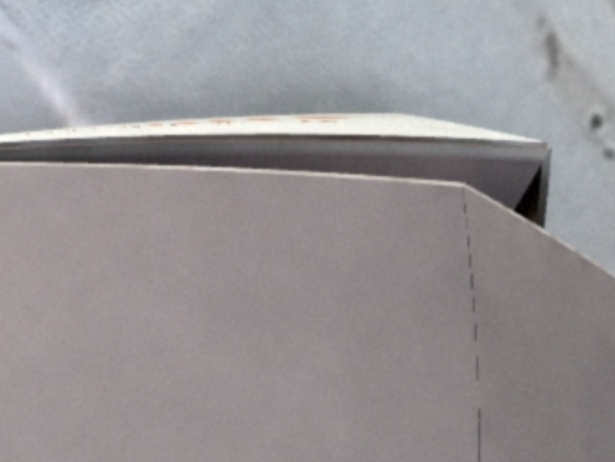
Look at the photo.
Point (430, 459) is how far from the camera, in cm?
3.1

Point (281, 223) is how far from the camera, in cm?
3.1

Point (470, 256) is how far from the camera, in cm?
2.8

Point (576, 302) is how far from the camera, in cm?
2.7

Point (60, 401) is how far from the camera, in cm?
4.1

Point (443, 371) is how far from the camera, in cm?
3.0

